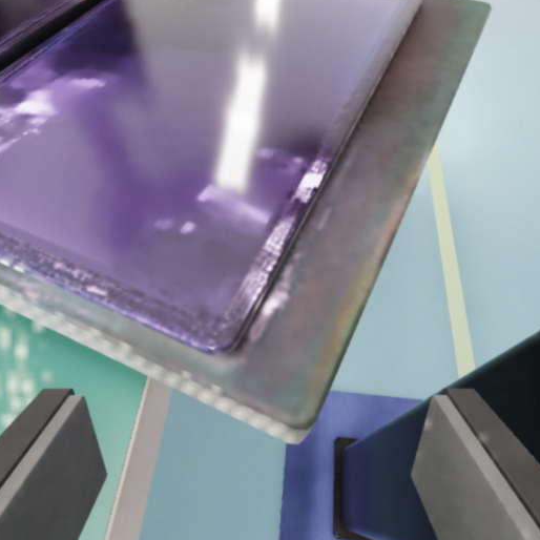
Q1. In the image from the wrist camera, what shift lines the gripper up on the purple rectangular panel at (128,109)?
A1. The move is 0.057 m left and 0.074 m up.

Q2. From the wrist camera, does the point at (209,228) show up left or right of the gripper?
A2. The answer is left.

Q3. Please give the horizontal and the vertical move that line up the jaws with the point at (247,88).
A3. Just 0.006 m left and 0.083 m up.

Q4. How distant is the point at (249,370) from the gripper fingertips?
A4. It's 0.025 m.

Q5. In the end effector frame, what up/down move lines me up with the point at (209,228)?
A5. Go 0.036 m up.

Q6. I need the approach-axis distance from the fingertips to the purple rectangular panel at (128,109).
A6. Close to 0.113 m.

